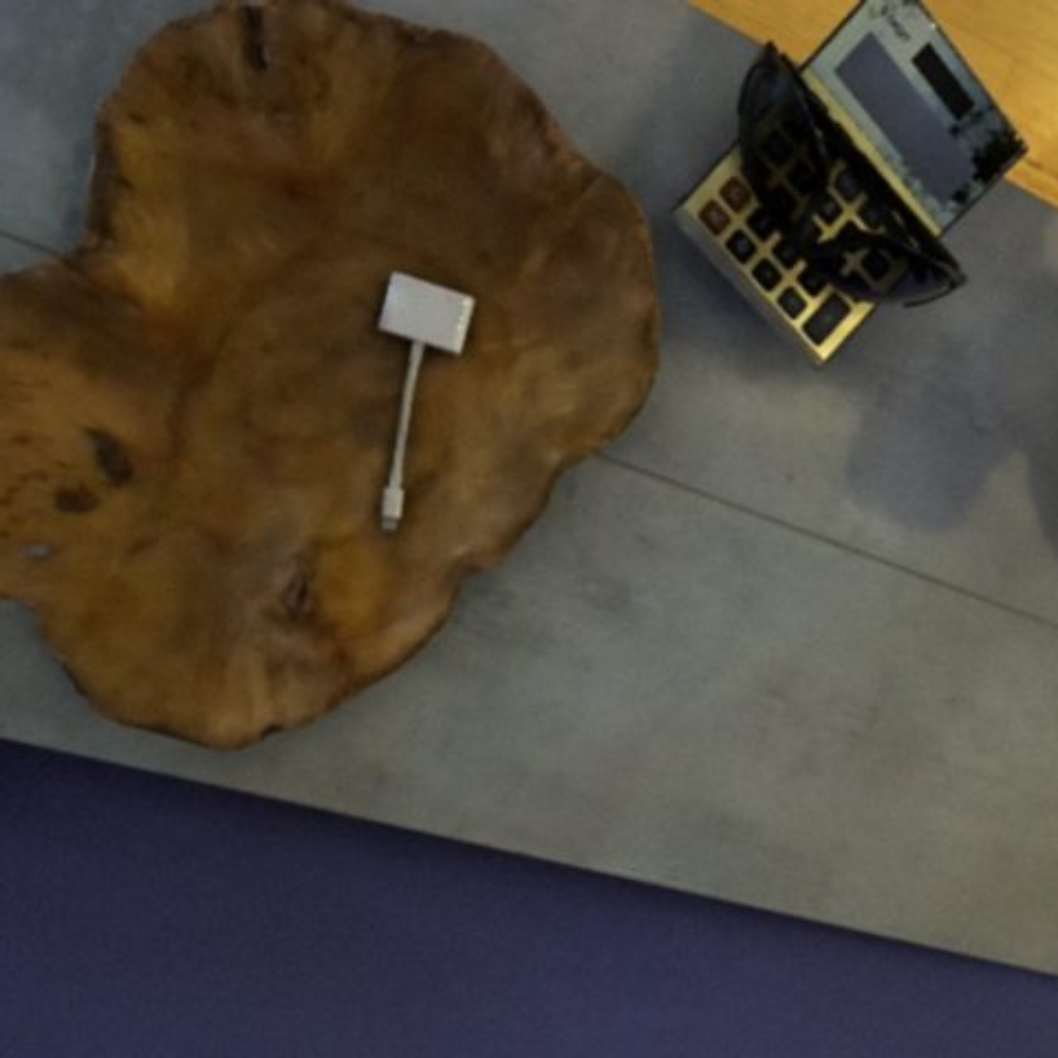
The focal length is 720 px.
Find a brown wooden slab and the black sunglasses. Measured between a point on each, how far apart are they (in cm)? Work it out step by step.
Brown wooden slab: at (210, 543), depth ≈ 32.8 cm
Black sunglasses: at (790, 124), depth ≈ 29.3 cm
Difference across the image ≈ 30.6 cm
Depth difference = 32.8 - 29.3 = 3.5 cm
Straight-line distance = √(difference across the image² + depth difference²) = √(30.6² + 3.5²) = 30.8 cm
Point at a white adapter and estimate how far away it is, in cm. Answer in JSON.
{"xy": [408, 311], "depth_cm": 32.8}
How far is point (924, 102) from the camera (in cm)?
32.9
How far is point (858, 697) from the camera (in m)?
0.431
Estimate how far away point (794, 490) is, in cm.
40.3
